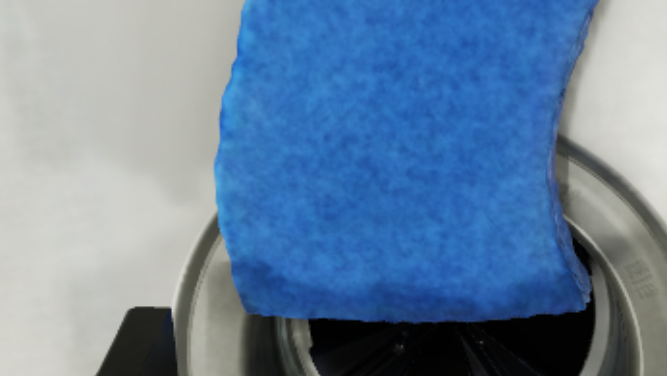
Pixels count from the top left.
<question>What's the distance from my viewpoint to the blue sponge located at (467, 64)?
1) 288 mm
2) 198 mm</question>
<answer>2</answer>
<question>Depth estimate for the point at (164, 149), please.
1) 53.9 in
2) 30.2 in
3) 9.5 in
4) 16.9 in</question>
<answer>3</answer>
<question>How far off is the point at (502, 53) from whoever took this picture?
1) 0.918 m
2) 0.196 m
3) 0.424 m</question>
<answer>2</answer>
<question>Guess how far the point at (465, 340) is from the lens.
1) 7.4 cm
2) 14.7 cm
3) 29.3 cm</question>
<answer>3</answer>
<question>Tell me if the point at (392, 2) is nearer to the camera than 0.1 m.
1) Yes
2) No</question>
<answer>2</answer>
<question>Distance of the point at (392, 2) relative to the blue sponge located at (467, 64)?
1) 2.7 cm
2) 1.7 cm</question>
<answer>2</answer>
